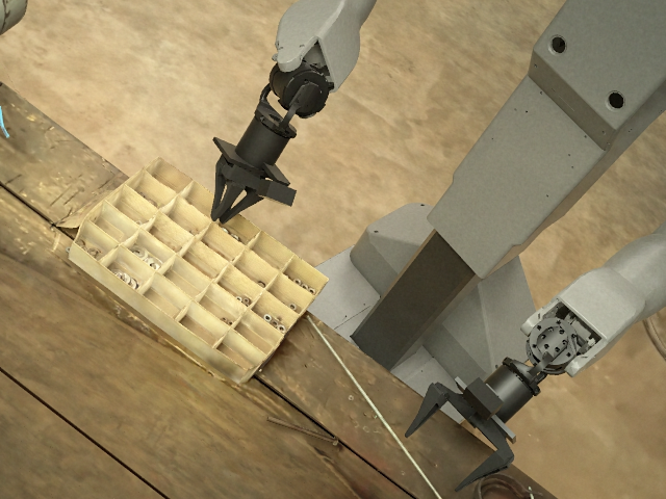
the curved brown metal bands at (513, 480) distance from lens: 1.26 m
the long bolt at (301, 429) distance from lens: 1.20 m
the beige parts tray at (190, 317) distance from lens: 1.24 m
point (614, 332) distance from lens: 1.15 m
point (291, 60) distance from lens: 1.14 m
point (521, 279) distance from lens: 2.10 m
farther of point (591, 2) and point (440, 202): Point (440, 202)
camera distance difference point (508, 312) vs point (502, 450): 0.96 m
